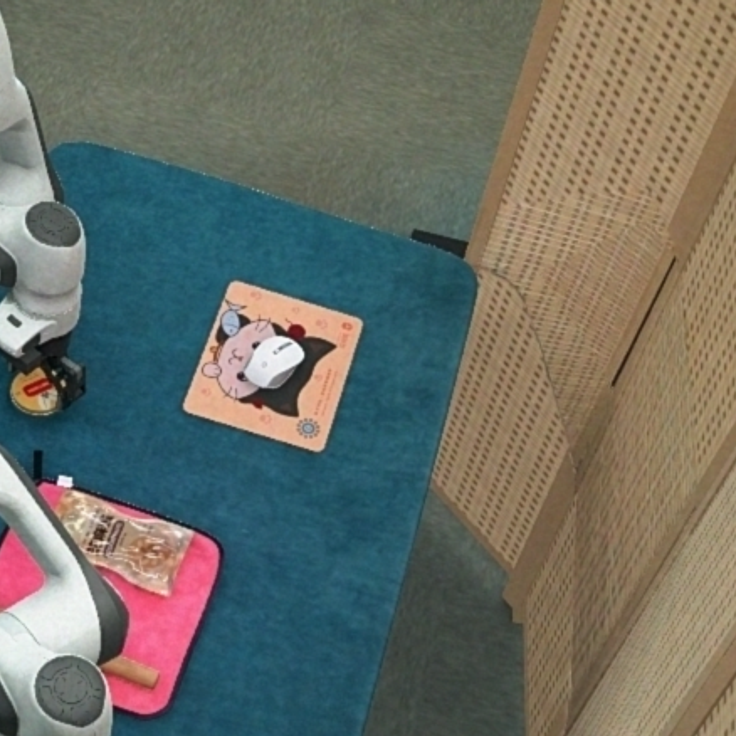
(1) Grasp planning: width of the cartoon mousepad located at (288, 407)?
Solution: 0.7ft
